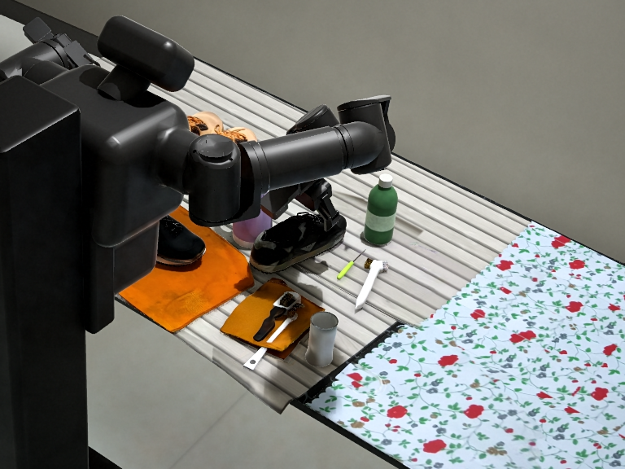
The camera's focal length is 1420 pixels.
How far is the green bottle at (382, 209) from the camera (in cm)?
303.6
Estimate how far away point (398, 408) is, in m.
2.700
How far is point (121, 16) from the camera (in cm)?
241.6
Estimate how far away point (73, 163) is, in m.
2.284
